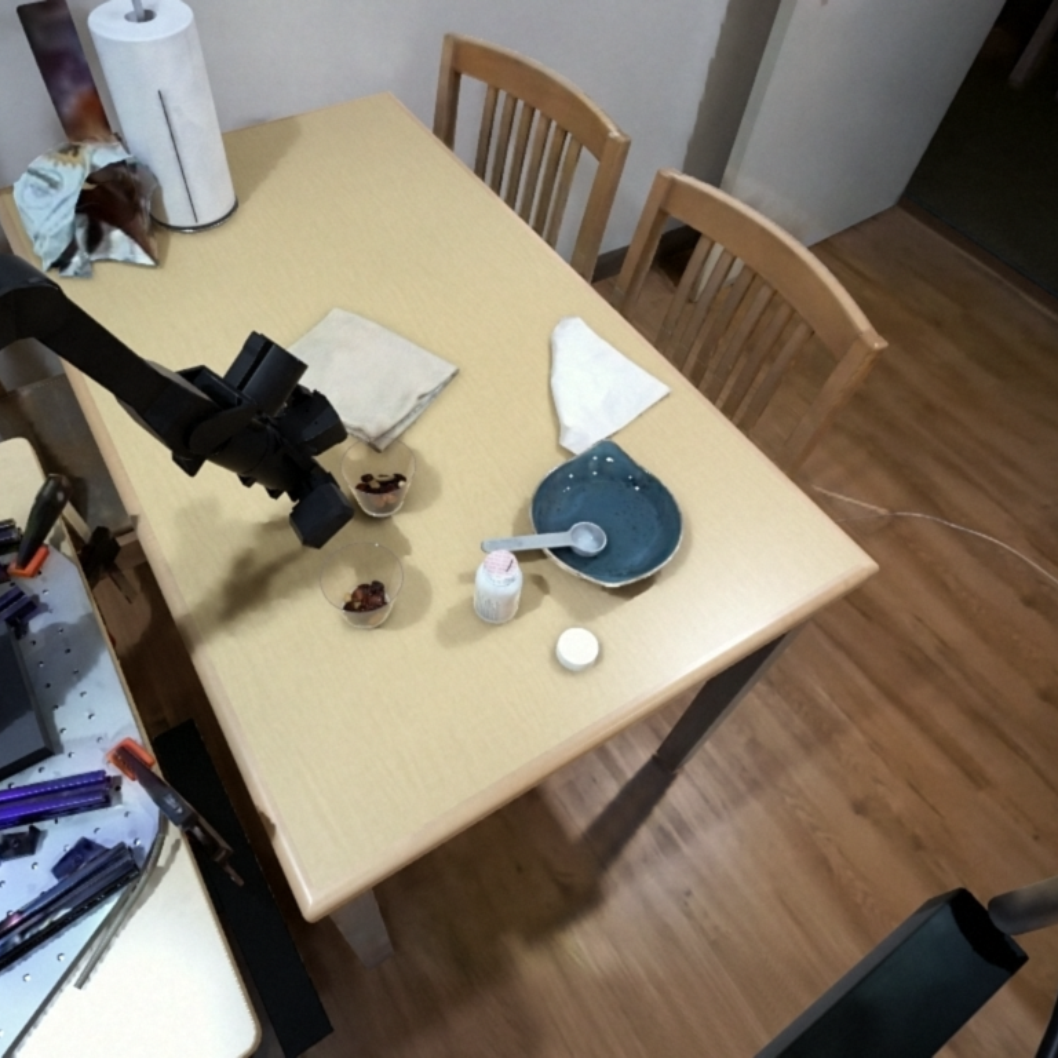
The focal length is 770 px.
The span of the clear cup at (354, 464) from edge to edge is 8.8cm.
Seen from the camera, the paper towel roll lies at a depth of 103.1cm.
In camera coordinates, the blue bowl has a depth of 93.3cm.
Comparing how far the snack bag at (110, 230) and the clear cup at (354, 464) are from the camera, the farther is the snack bag.
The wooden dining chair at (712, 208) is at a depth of 119.9cm.
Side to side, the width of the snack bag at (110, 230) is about 19.5cm.
